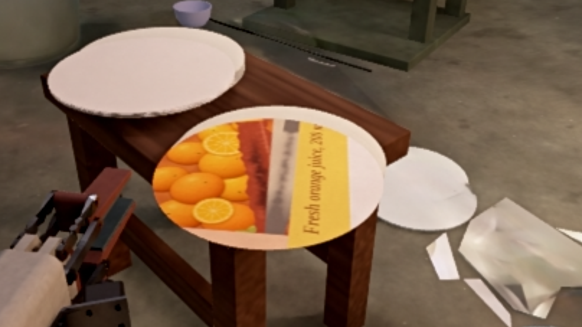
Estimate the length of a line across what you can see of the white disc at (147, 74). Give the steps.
Physical size ≈ 20.2 cm
Edges: (49, 83), (234, 67)
Size in pixels = sqrt((234 - 49)^2 + (83 - 67)^2) = 186 px
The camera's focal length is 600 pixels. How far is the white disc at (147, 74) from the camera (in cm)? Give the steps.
Depth = focal length * physical size / size in pixels = 600 * 20.2 / 186 = 65.2 cm
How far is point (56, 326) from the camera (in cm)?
33.5
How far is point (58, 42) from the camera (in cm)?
145.2
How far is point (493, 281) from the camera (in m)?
0.864
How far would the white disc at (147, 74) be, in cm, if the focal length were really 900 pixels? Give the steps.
Depth = focal length * physical size / size in pixels = 900 * 20.2 / 186 = 97.7 cm
